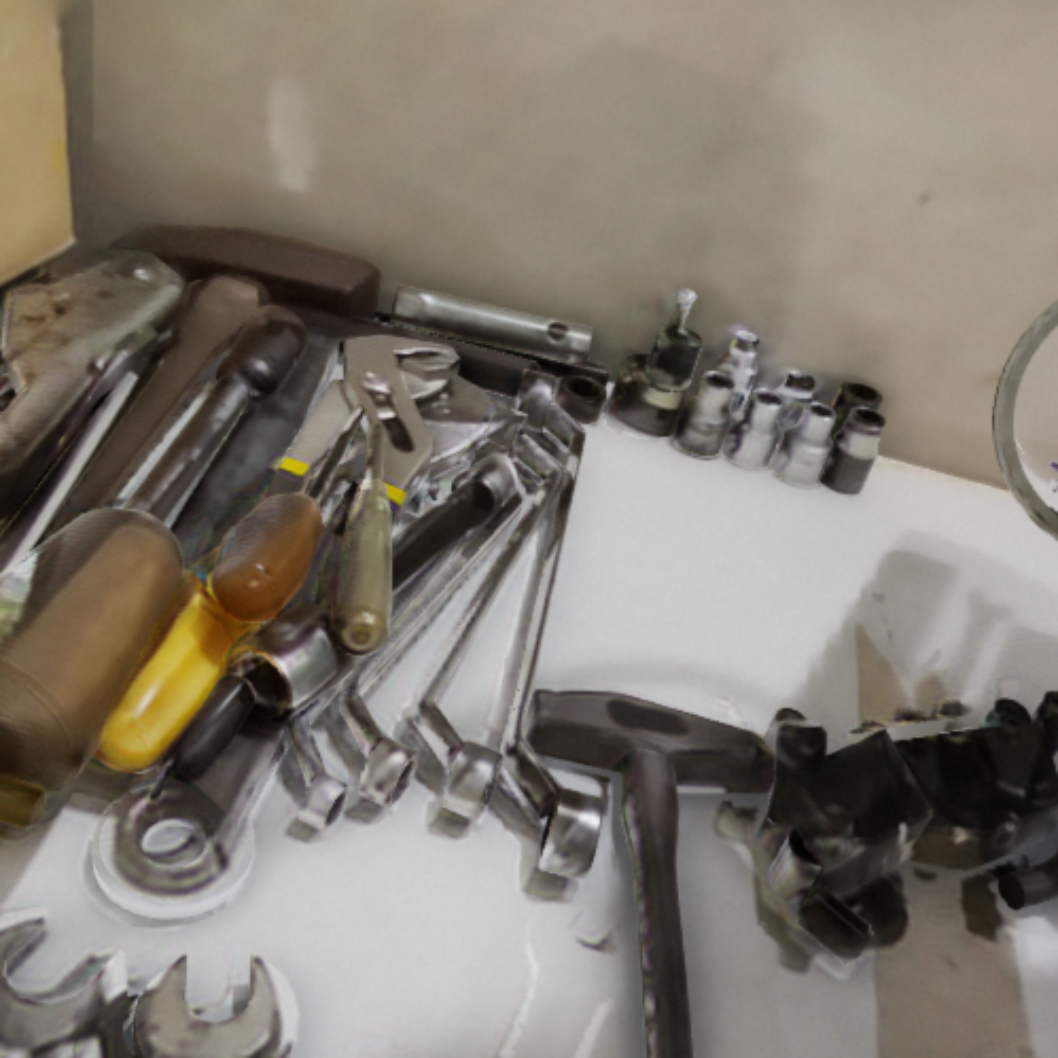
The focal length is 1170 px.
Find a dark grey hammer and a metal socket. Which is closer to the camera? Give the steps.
Dark grey hammer: at (654, 753), depth: about 38.0 cm
Metal socket: at (859, 444), depth: about 55.5 cm
Comparison: 38.0 < 55.5
Answer: dark grey hammer
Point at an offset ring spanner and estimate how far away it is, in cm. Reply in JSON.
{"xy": [327, 794], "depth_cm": 34.2}
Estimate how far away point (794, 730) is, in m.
0.362
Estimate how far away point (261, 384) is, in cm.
49.9
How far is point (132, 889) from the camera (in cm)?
31.2
